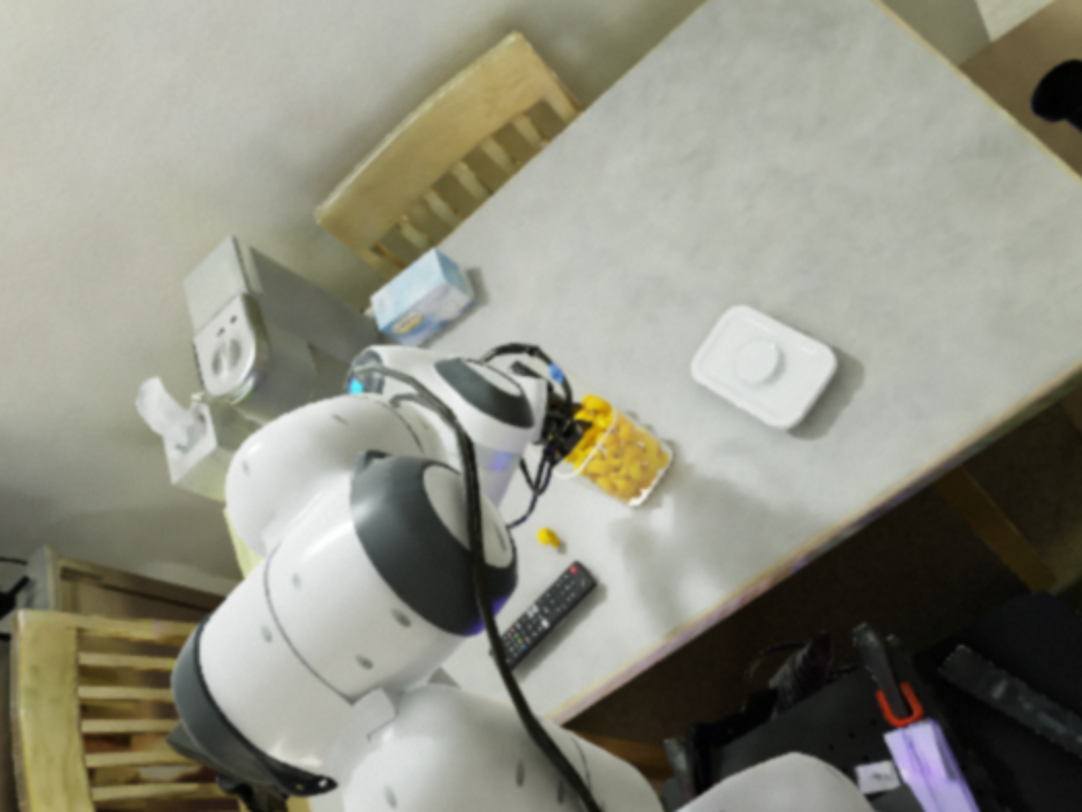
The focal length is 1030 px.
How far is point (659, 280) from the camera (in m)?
1.337
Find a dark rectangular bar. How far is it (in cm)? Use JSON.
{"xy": [1027, 708], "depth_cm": 94.9}
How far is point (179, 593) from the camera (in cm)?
236.2
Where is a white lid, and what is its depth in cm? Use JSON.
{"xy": [774, 368], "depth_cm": 115.1}
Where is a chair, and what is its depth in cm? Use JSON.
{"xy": [58, 722], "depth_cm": 169.2}
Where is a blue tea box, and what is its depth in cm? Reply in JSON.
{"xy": [410, 292], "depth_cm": 150.2}
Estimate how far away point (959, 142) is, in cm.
114.7
